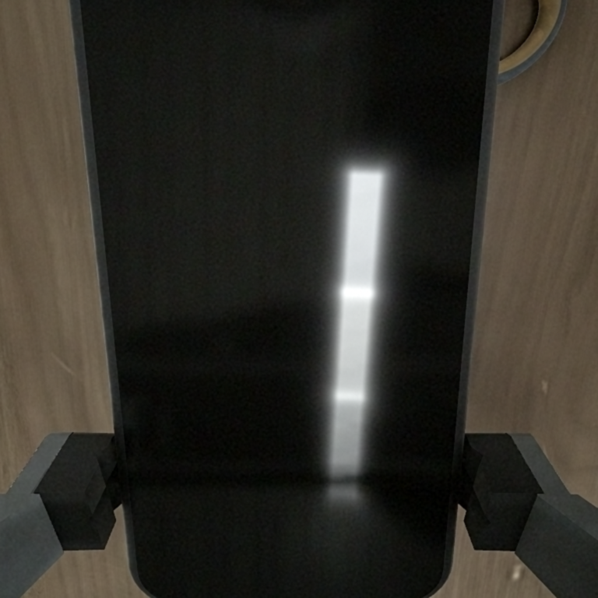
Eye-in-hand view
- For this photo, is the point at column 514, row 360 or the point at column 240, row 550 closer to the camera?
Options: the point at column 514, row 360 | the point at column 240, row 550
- the point at column 240, row 550
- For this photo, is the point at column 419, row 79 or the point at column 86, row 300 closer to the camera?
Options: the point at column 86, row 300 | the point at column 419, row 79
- the point at column 419, row 79
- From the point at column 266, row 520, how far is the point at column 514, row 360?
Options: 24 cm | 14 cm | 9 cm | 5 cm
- 14 cm
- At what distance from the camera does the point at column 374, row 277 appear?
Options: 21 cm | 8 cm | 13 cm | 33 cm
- 8 cm
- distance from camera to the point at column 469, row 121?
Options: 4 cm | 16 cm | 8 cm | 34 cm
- 8 cm
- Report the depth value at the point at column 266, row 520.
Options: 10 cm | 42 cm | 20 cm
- 10 cm
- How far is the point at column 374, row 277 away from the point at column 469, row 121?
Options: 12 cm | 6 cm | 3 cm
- 3 cm
